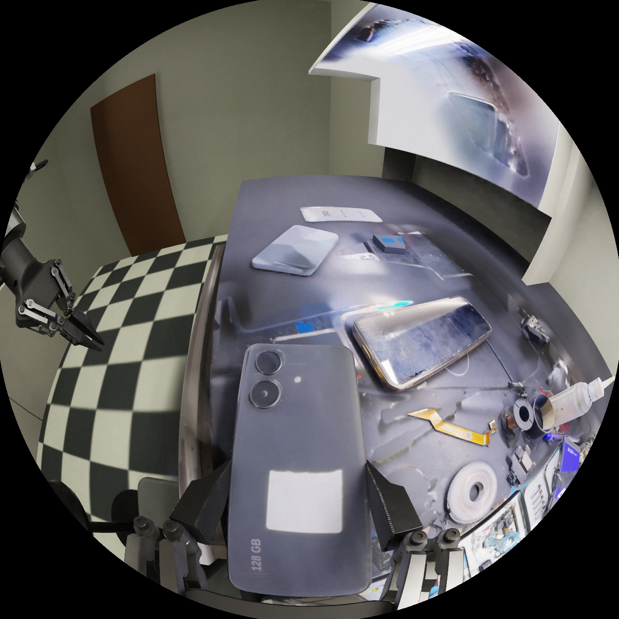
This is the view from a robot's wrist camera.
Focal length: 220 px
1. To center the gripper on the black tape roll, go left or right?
Right.
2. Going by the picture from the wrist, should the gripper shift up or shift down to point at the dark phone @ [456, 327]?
Up.
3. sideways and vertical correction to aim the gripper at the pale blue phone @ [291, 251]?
Left by 0.018 metres, up by 0.161 metres.
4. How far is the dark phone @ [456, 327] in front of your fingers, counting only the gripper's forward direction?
~0.086 metres.
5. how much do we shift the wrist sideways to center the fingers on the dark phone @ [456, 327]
Right by 0.161 metres.
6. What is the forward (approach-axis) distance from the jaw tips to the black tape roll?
~0.006 metres.
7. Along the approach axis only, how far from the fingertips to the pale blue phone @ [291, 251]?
~0.190 metres.
